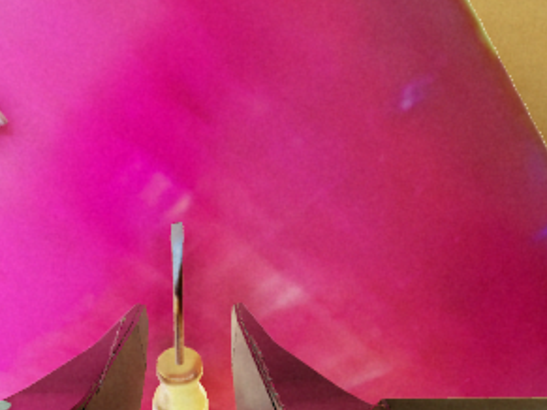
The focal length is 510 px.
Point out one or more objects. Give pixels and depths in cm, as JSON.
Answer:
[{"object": "small pale yellow screwdriver", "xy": [185, 399], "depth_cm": 16.6}]

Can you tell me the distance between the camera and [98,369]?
91mm

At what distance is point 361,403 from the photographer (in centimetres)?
7.9

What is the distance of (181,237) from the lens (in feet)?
0.45

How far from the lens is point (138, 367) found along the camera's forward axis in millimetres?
127

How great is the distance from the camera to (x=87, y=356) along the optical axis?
9.8cm

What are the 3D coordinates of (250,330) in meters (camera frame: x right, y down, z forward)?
(-0.006, 0.030, 0.119)

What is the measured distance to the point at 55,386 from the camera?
0.271 ft

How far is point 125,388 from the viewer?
0.11 m

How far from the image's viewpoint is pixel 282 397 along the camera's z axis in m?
0.08

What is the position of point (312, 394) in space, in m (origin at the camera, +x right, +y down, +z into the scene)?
(0.006, 0.031, 0.083)
